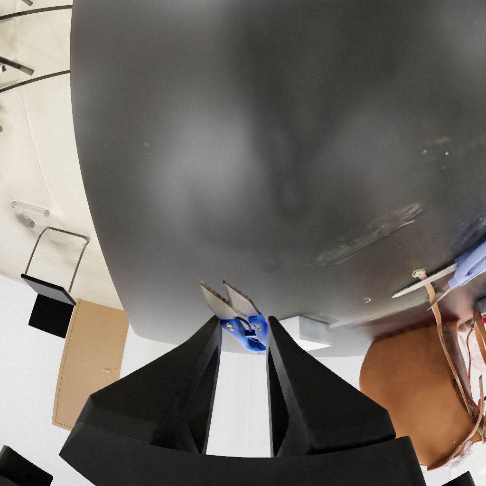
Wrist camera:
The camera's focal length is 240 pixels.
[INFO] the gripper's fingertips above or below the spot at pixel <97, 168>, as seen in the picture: Below.
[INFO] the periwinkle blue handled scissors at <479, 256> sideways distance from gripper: 8 in to the right.
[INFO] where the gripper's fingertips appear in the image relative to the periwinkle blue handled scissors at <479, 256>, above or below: Below.
